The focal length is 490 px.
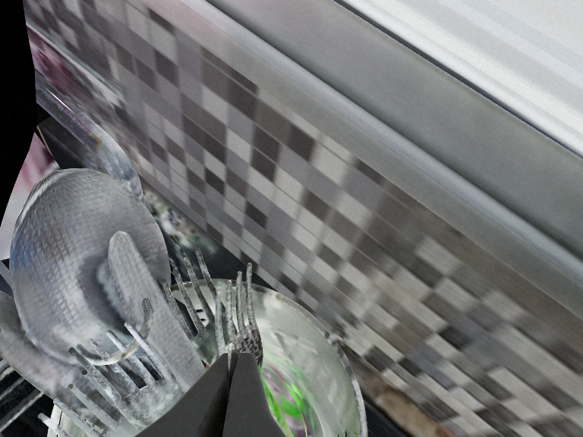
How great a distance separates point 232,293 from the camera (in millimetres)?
211

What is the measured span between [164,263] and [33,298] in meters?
0.047

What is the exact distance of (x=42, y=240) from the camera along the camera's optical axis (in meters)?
0.142

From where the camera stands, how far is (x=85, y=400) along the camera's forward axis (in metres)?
0.166

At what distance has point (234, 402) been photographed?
91mm

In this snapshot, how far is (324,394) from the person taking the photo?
0.240 meters

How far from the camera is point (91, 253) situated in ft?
0.529

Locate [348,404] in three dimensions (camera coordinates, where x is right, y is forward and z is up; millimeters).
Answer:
(24, 206, -78)

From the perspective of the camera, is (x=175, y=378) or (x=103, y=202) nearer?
(x=103, y=202)

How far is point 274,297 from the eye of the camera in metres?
0.202

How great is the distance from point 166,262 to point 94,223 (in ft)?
0.103

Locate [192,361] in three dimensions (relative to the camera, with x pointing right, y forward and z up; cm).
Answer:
(-3.9, 19.4, -5.6)

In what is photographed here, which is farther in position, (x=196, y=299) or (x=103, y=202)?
(x=196, y=299)

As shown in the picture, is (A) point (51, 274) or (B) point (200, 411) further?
(A) point (51, 274)

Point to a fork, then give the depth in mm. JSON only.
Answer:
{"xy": [250, 342], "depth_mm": 213}

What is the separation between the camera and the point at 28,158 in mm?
197

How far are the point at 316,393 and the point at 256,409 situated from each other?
0.177m

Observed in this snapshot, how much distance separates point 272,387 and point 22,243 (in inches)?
8.51
